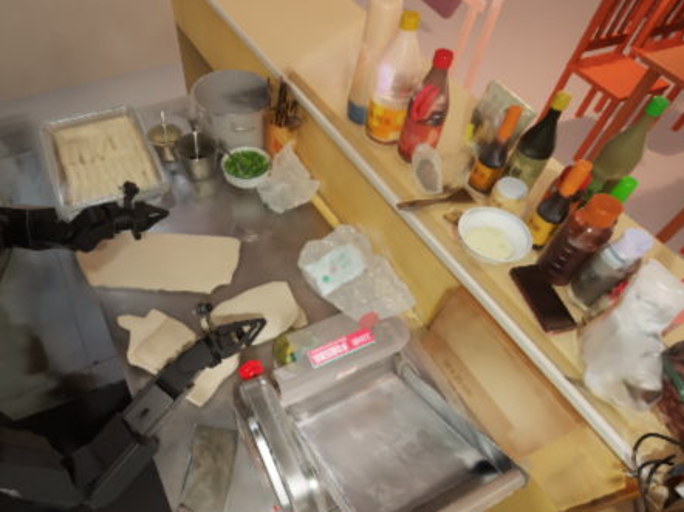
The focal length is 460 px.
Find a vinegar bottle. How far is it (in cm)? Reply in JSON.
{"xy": [528, 166], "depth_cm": 107.3}
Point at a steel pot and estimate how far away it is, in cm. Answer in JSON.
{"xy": [242, 98], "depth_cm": 177.0}
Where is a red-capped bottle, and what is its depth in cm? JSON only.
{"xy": [426, 122], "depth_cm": 117.1}
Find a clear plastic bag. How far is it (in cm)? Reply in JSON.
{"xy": [287, 172], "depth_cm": 156.6}
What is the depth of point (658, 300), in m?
0.815
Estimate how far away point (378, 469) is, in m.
0.735
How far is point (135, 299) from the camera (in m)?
1.336
